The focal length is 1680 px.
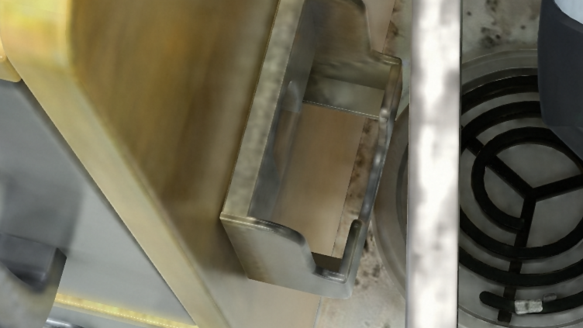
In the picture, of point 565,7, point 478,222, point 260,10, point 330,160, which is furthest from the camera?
point 478,222

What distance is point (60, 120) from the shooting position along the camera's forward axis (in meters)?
0.30

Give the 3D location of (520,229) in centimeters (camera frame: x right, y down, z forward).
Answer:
(9.4, 2.7, 69.1)

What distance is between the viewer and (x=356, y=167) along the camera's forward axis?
72.2 centimetres

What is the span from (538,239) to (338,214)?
84 mm

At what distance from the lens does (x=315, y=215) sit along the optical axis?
62.7 cm

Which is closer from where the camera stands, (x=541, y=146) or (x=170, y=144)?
(x=170, y=144)

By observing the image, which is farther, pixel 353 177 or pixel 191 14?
pixel 353 177

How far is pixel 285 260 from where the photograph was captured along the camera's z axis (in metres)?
0.46

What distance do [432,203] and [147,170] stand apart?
6.8cm

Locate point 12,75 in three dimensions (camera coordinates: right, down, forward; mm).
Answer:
(-47, -15, 281)

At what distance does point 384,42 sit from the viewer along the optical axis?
737 millimetres

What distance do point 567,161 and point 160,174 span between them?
1.272 feet

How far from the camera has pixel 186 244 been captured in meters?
0.39

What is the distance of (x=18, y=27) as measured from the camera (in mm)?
264

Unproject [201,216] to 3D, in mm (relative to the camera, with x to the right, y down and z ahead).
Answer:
(-22, 13, 405)

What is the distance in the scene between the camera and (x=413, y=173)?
11.73 inches

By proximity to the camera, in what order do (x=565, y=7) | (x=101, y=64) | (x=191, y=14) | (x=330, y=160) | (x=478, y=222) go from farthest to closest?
1. (x=478, y=222)
2. (x=330, y=160)
3. (x=191, y=14)
4. (x=565, y=7)
5. (x=101, y=64)

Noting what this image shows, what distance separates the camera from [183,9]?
33.7 centimetres

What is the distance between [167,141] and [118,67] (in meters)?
0.06

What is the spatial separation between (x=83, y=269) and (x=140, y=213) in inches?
4.27

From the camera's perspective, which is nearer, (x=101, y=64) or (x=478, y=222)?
(x=101, y=64)

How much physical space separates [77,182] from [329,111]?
250 mm
